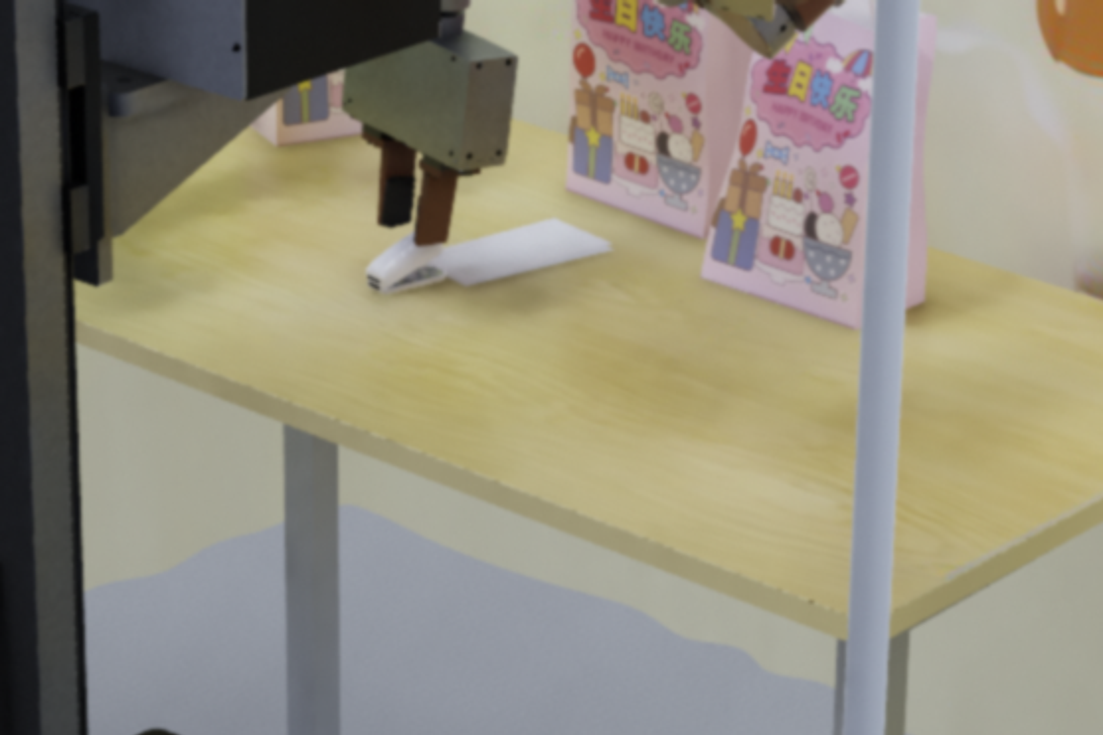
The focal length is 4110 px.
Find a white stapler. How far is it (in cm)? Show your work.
Pixel: (394, 261)
Endpoints: (365, 271), (442, 252)
Span in pixels = sqrt((442 - 365)^2 + (271 - 252)^2) = 79 px
Real span ≈ 5.9 cm
Distance = focal length * real span / span in pixels = 4110 * 5.9 / 79 = 306.9 cm
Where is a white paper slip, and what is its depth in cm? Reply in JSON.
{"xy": [522, 245], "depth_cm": 310.0}
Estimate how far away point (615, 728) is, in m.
3.995
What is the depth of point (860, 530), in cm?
213.8
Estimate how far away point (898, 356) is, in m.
2.102
